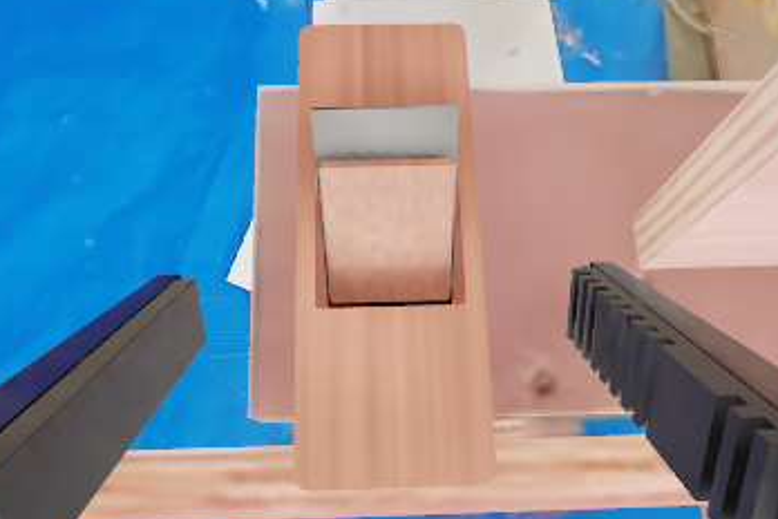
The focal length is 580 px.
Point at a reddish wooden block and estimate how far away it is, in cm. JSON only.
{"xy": [385, 213], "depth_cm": 12.3}
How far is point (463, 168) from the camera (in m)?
0.130
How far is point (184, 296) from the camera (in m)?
0.088
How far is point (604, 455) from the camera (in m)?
0.143
